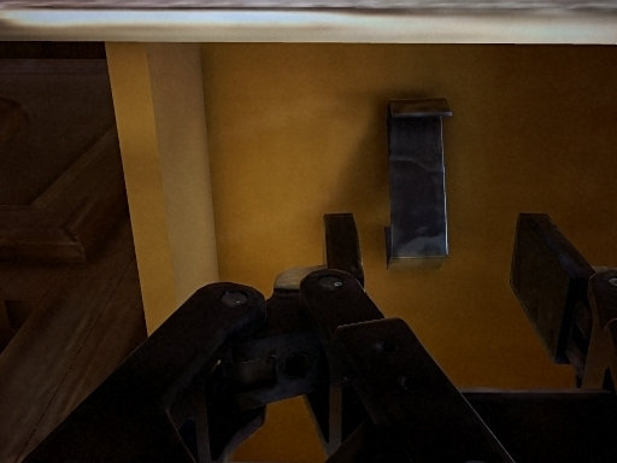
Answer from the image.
Query: Tell me how to nudge the arm so it's aiming right at the point at <41, 333>. Answer in mm.
Result: left 175 mm, down 108 mm
Query: Is the tool tip closer to the dark metallic bracket or the point at <311, 206>?
Result: the dark metallic bracket
Query: Approach-axis distance from fingertips to the point at <25, 197>, please. Answer in mm.
Result: 276 mm
Query: Left or right of the gripper: the point at <25, 197>?
Result: left
